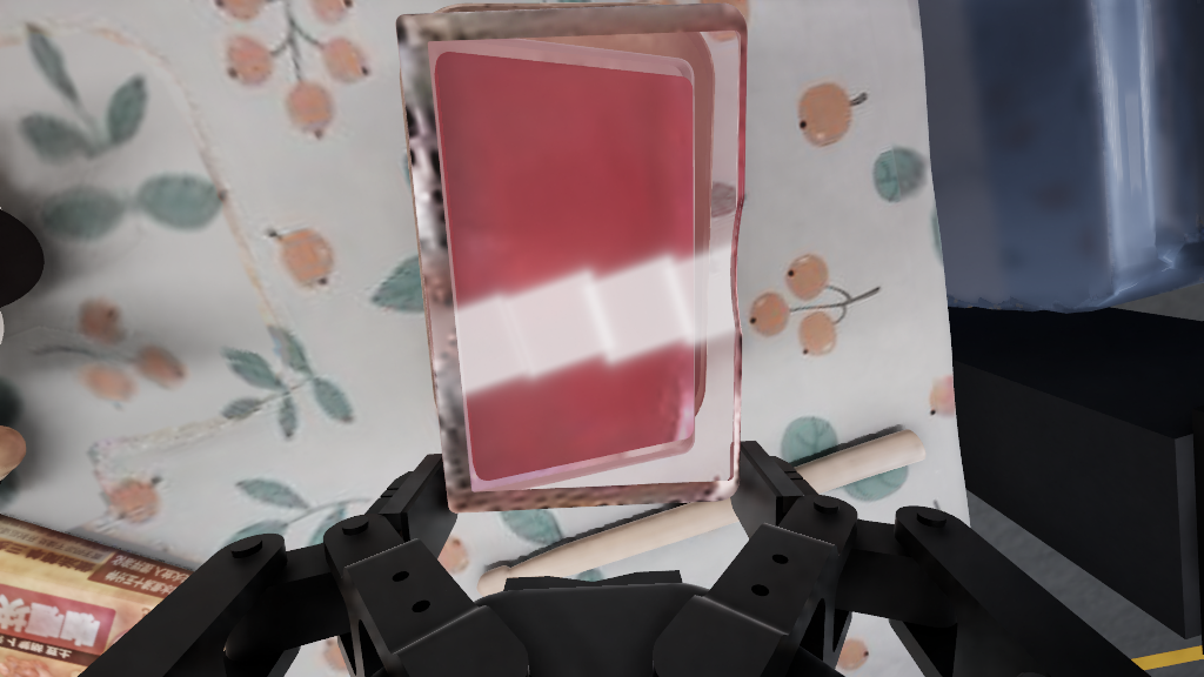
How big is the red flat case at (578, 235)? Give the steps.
True span ~ 12.9 cm
Endpoints: (570, 8), (588, 506)
Apparent span = sqrt((588 - 570)**2 + (506 - 8)**2) = 498 px
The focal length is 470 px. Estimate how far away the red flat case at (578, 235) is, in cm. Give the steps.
Depth = focal length * true span / apparent span = 470 * 12.9 / 498 = 12.2 cm
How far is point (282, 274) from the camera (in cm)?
21.8
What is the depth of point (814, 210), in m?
0.220
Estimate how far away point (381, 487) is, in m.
0.244
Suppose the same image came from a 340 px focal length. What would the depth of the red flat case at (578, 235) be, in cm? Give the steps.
Depth = focal length * true span / apparent span = 340 * 12.9 / 498 = 8.8 cm
